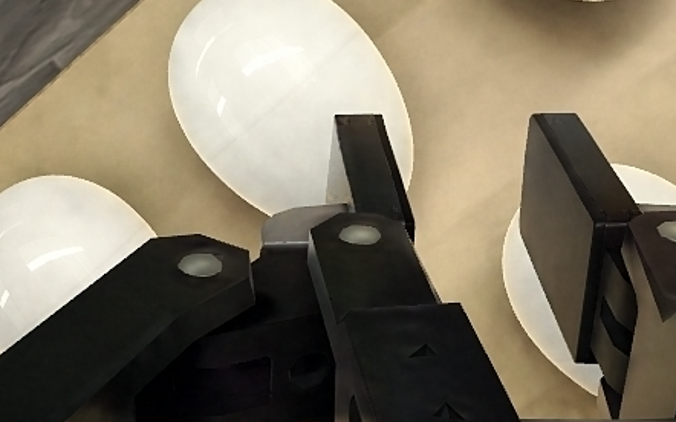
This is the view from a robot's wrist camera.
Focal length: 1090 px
How far does the camera sit from point x=571, y=321?
Approximately 5.8 inches
How far does the camera sit from point x=260, y=9?
Approximately 8.7 inches
How far does the camera sit from point x=652, y=415?
Approximately 4.5 inches
How far does the camera sit from point x=552, y=156?
Approximately 6.1 inches
How far does the camera sit from point x=120, y=251?
Approximately 9.5 inches
How far does the camera sit from point x=13, y=413?
Approximately 3.7 inches
